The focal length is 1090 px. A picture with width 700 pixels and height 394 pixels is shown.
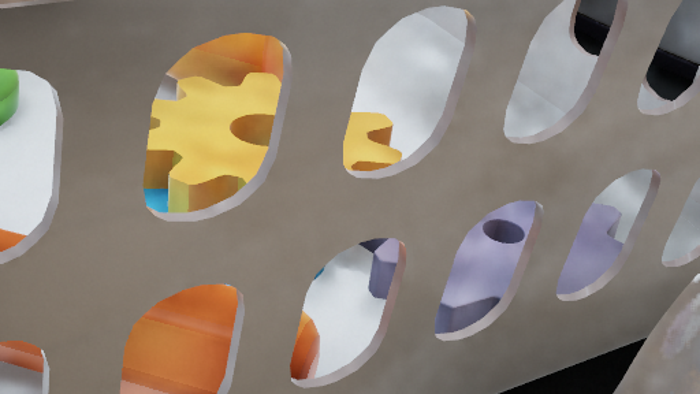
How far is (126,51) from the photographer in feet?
0.325

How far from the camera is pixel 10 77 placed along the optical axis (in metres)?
0.243

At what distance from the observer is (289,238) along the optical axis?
0.427 feet

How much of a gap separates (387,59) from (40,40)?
0.210 meters

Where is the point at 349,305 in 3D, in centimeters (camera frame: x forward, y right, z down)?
(20.4, 0.0, 2.0)

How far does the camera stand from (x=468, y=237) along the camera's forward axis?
212 millimetres

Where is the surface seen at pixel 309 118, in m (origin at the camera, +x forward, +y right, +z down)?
(0.119, -0.004, -0.009)

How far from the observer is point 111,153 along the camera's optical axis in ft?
0.349

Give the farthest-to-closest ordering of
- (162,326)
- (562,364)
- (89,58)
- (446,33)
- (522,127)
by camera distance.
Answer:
(446,33) → (522,127) → (562,364) → (162,326) → (89,58)

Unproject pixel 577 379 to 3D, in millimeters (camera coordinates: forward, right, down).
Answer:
(203, 43, 34)

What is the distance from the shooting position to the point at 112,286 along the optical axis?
119mm

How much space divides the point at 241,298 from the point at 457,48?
7.39 inches

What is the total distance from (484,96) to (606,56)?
0.81 inches

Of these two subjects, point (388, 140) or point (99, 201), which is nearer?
point (99, 201)

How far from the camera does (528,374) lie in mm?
188

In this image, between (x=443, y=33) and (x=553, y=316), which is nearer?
(x=553, y=316)

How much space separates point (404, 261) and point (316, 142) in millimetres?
31

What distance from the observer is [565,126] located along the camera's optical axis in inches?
5.83

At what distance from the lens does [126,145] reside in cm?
10.7

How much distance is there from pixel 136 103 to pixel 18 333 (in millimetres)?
30

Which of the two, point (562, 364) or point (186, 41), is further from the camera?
point (562, 364)

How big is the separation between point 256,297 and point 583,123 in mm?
52

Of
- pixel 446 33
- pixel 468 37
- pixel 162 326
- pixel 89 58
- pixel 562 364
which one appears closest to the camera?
pixel 89 58
